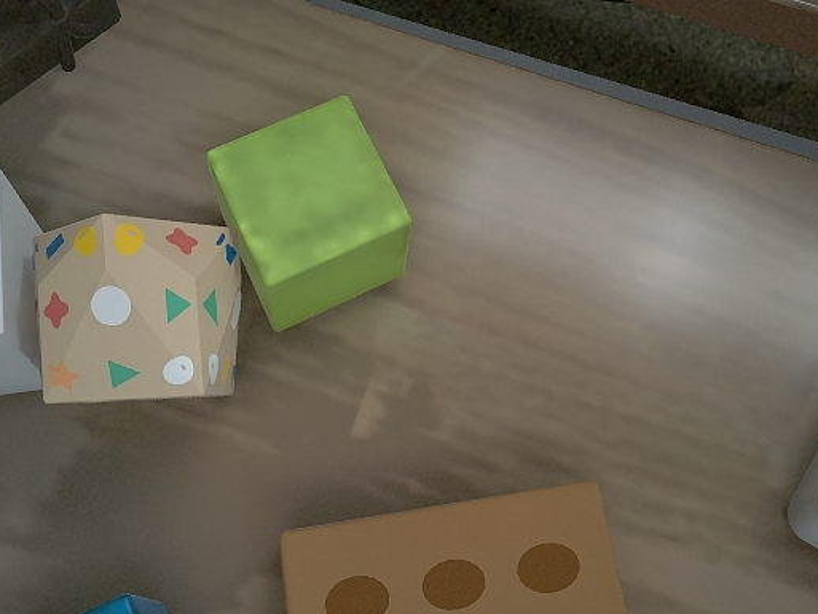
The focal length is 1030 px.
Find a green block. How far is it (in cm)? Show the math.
Pixel: (300, 238)
Edge pixels: (274, 122), (352, 298)
Span in pixels = √((352 − 274)² + (298 − 122)²) = 193 px
Physical span ≈ 7.1 cm
Distance from the camera = focal length × physical span ÷ span in pixels = 1030 × 7.1 ÷ 193 = 37.9 cm
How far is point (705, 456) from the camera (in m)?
0.382
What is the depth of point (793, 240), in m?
0.418
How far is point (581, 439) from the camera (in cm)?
38.3
